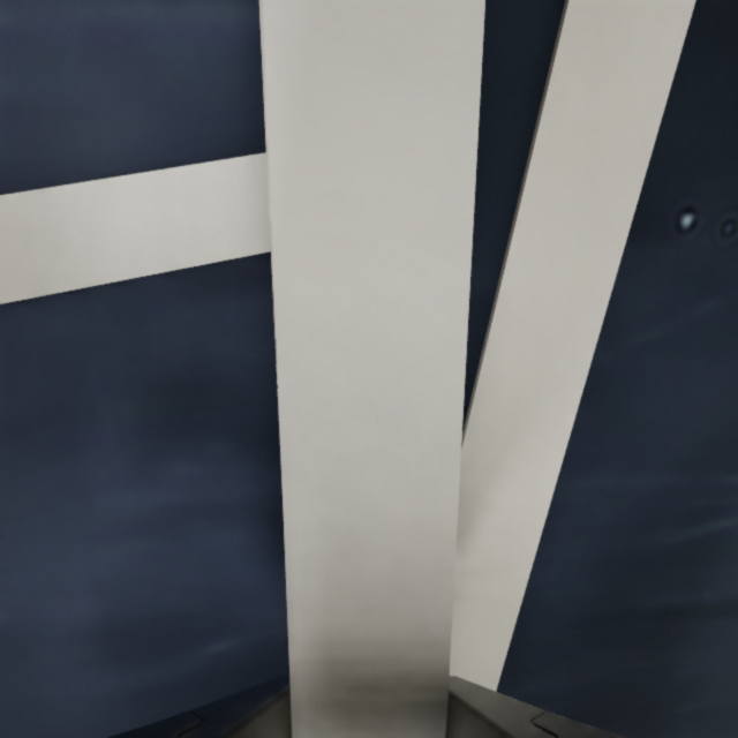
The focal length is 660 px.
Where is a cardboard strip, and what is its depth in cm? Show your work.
Position in the image: (378, 168)
Opposite edges: (278, 369), (465, 369)
Apparent span = 465 - 278 = 187 px
Real span ≈ 2.6 cm
Depth = focal length × real span / apparent span = 660 × 2.6 / 187 = 9.2 cm
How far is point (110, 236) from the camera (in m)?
0.107
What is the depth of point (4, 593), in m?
0.124
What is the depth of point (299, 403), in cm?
9.4
